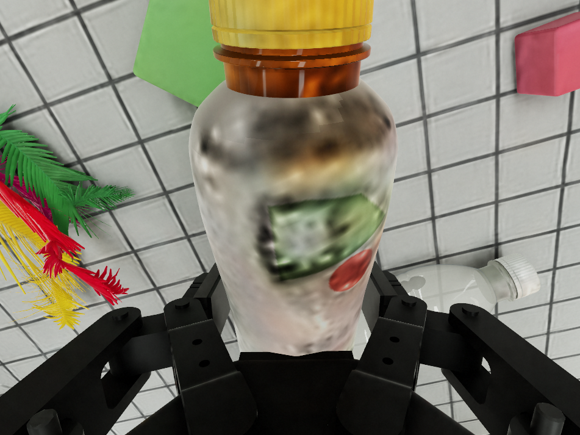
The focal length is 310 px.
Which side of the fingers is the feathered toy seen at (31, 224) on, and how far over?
Left 17.3 centimetres.
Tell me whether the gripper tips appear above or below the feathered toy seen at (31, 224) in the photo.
Below.
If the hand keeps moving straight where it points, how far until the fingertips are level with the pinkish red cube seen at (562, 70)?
~4.6 centimetres.
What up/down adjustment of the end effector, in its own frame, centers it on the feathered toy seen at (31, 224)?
Up 1.2 centimetres.
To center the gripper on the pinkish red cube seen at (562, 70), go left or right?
Right.
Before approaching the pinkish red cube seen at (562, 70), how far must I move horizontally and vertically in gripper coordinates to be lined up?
Right 14.3 centimetres / up 10.1 centimetres.
